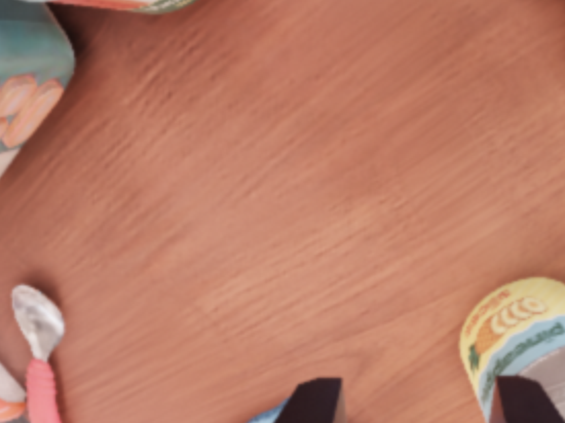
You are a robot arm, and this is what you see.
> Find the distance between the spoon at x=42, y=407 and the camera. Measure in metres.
It's about 0.245 metres away.
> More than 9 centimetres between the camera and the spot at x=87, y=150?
yes
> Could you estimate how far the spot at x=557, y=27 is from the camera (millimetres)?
Roughly 159 millimetres from the viewpoint.
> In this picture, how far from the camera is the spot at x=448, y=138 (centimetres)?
18.2 centimetres from the camera.
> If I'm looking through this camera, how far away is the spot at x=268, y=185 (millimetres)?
I'd estimate 198 millimetres.
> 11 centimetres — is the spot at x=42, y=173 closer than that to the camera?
no
